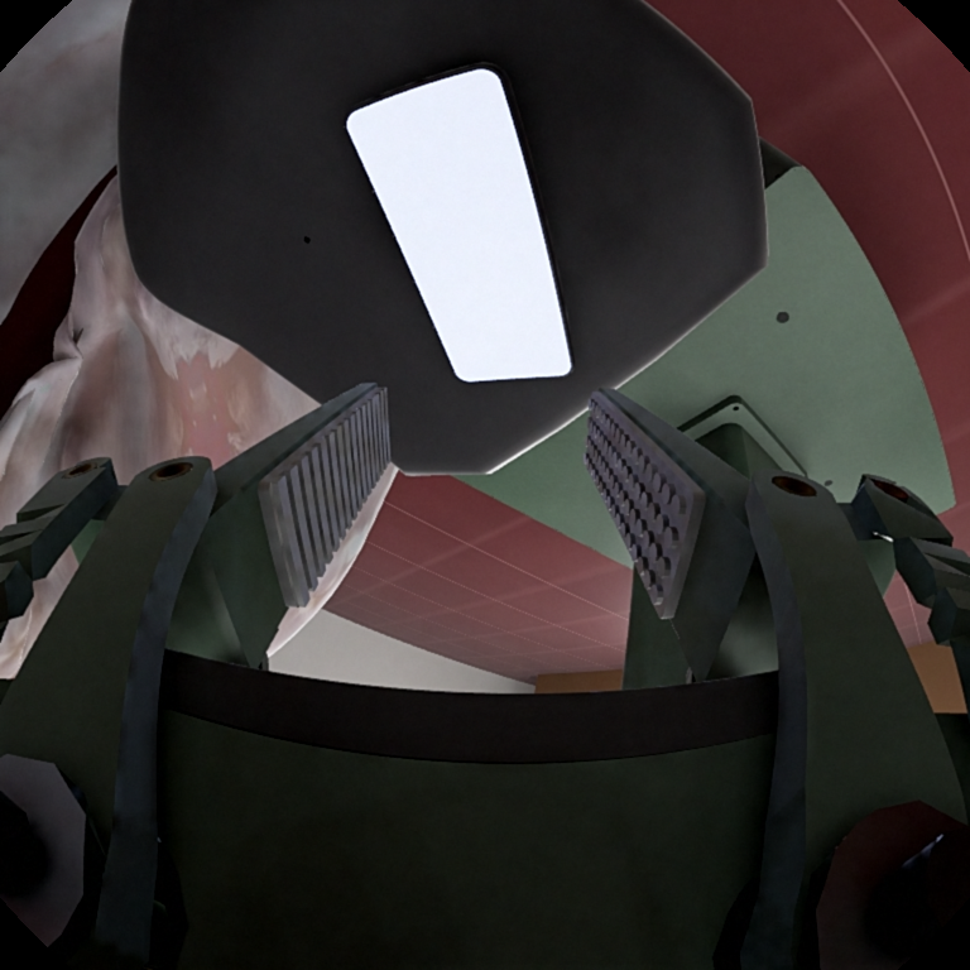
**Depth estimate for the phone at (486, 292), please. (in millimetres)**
194 mm

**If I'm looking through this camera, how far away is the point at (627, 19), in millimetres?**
87 mm

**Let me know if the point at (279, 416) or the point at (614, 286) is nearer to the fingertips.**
The point at (614, 286)

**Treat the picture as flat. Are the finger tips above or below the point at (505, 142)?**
Below

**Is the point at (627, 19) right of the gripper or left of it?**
Right

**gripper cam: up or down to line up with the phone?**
Up

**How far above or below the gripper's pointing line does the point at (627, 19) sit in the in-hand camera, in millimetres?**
Up: 151 mm

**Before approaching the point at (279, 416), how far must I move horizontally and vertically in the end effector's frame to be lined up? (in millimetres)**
Left: 212 mm, down: 65 mm

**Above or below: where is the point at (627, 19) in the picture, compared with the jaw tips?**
Above

